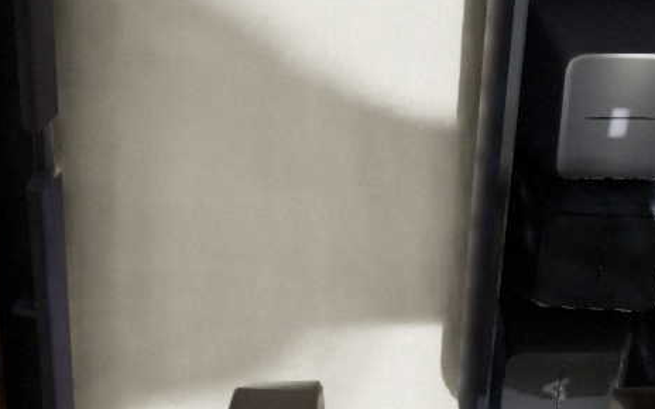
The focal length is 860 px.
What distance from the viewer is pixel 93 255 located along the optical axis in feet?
0.37

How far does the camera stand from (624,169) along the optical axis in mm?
87

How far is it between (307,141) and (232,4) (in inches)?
0.72

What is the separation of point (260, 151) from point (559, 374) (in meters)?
0.04

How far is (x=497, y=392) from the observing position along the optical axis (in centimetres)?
10.6

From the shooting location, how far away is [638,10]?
86mm

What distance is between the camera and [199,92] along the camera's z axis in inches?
3.91

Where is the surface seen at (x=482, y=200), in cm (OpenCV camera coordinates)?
(1.7, 0.0, 9.1)

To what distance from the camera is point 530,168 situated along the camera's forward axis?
0.312 feet

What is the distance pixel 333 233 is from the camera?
10.8cm

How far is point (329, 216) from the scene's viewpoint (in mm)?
106

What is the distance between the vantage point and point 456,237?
0.11 metres

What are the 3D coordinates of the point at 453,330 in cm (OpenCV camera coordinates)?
(1.7, 1.7, 11.4)

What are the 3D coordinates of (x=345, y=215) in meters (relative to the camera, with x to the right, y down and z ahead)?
(0.002, 0.001, 0.106)

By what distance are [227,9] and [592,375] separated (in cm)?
6.0
